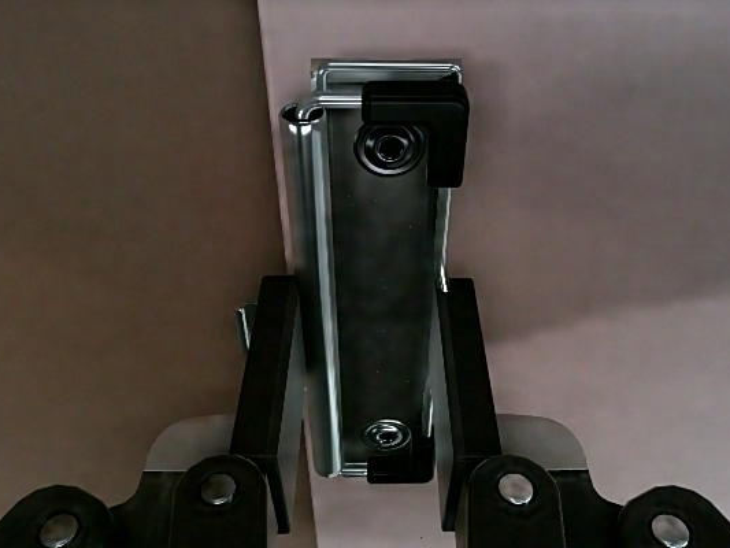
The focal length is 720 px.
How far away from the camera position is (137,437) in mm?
166

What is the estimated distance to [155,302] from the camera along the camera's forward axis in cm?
13.7

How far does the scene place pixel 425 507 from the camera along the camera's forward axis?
17.8 centimetres

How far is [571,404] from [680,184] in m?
0.056

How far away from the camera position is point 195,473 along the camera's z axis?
0.093 m

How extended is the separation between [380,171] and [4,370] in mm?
94

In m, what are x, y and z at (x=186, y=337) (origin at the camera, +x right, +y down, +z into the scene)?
(-0.035, 0.013, 0.143)

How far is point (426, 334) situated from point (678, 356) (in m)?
0.050

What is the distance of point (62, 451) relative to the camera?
170 millimetres

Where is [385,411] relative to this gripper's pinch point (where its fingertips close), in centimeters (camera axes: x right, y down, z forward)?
(0.3, 2.1, 1.9)

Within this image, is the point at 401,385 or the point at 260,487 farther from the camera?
the point at 401,385

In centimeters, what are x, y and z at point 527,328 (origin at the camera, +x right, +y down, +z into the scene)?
(3.1, 1.0, 13.5)

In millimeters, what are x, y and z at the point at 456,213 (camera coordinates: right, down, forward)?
(15, -10, 117)

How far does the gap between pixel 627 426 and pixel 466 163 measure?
7.9cm

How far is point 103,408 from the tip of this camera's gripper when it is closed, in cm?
6.8

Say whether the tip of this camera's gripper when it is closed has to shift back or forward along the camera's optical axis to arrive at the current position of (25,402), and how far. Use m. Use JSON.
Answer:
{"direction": "forward", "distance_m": 0.025}

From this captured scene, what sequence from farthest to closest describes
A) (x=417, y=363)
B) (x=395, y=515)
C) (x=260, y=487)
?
1. (x=395, y=515)
2. (x=417, y=363)
3. (x=260, y=487)

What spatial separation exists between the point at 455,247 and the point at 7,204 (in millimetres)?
76

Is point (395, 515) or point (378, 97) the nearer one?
point (378, 97)

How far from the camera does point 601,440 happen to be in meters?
0.158

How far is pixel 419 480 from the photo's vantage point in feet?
0.523

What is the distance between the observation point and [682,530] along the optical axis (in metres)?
0.086

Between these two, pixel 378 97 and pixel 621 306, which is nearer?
pixel 378 97

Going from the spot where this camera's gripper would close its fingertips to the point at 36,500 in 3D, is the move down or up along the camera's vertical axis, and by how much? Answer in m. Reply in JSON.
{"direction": "down", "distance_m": 0.020}

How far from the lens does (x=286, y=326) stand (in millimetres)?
116

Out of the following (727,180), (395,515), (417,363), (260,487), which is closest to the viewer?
(260,487)

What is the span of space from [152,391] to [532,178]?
0.092 metres
